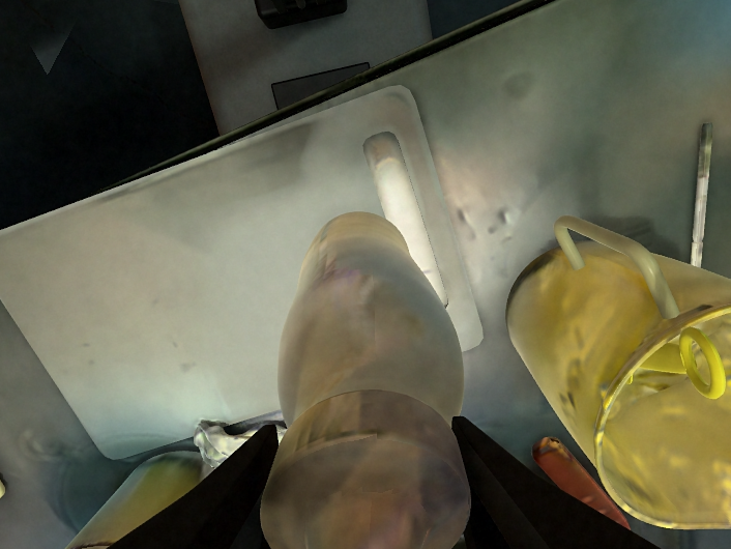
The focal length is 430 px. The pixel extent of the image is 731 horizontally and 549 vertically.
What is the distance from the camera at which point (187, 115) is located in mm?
1065

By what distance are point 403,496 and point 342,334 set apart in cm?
4.4

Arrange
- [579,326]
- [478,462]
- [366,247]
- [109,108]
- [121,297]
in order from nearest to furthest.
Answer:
[478,462] → [366,247] → [579,326] → [121,297] → [109,108]

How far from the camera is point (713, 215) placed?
317mm

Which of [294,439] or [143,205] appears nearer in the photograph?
[294,439]

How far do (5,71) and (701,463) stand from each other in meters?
1.422

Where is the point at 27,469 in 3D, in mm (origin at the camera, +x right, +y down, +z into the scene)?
(-288, 166, 369)

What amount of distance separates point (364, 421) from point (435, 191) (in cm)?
23.8

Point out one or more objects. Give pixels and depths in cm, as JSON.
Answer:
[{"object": "cutting board", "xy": [172, 311], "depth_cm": 32.2}, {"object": "yellow spatula", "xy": [668, 362], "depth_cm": 18.5}, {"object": "thin white pen", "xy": [698, 227], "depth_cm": 31.4}]

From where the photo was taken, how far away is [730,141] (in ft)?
0.989

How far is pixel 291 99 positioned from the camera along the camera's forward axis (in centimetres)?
86.9

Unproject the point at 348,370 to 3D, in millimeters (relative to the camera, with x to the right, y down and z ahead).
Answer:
(-4, 24, 106)

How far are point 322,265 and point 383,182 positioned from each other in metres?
0.165

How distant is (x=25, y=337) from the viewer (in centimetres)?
32.9

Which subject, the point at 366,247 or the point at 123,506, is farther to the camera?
the point at 123,506

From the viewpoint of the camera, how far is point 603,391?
201 mm

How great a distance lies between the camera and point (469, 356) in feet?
1.138

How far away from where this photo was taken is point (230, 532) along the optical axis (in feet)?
0.239
